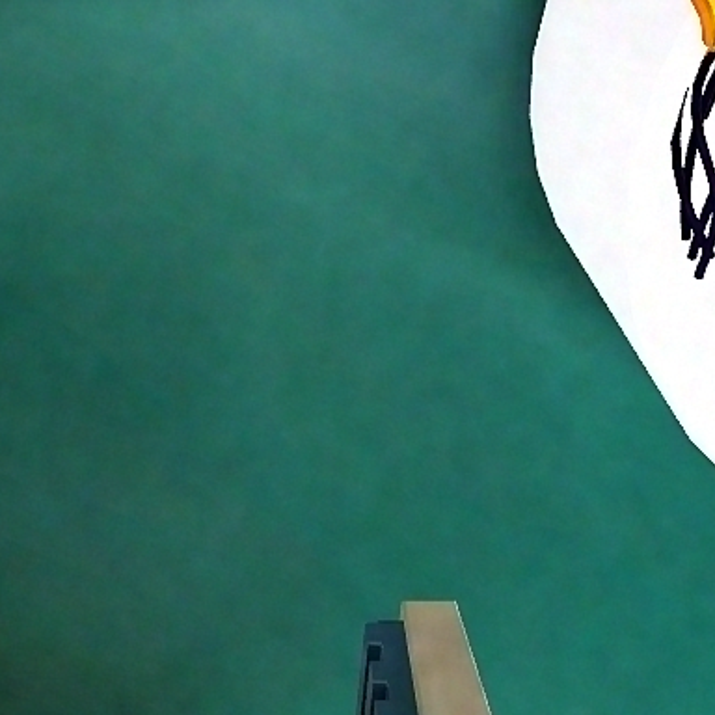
Relative to the TCP, is the surface at (x=548, y=101) off to the right? (yes/no) Answer: yes
Advance the TCP 200 millimetres along its approach direction: would it remain short of the surface at (x=548, y=101)? (yes/no) Answer: no
